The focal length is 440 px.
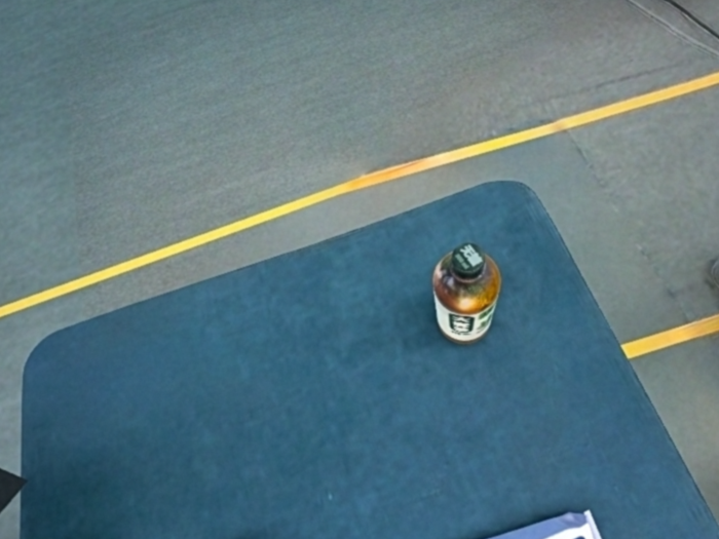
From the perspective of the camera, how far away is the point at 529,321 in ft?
1.699

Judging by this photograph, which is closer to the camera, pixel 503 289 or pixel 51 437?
pixel 503 289

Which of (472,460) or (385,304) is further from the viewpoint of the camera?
(385,304)

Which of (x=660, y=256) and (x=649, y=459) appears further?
(x=660, y=256)

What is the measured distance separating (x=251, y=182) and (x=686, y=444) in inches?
62.57

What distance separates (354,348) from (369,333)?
26mm

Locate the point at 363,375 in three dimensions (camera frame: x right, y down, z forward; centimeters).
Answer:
(0.8, 13.0, 53.5)

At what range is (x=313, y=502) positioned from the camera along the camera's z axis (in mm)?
488

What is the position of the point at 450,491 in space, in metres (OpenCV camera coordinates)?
(0.100, 0.242, 0.461)

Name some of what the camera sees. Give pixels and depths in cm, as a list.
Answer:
- drink bottle [452, 301]: 39.4 cm

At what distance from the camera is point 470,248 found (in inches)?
14.39

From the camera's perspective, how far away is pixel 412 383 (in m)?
0.518

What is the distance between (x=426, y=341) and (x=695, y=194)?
51.62 inches

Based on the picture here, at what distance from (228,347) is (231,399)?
6.7 centimetres

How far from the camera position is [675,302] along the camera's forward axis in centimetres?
117.7

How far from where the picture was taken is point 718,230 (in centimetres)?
123.5

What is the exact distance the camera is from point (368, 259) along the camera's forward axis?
1.967ft

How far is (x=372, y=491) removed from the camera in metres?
0.479
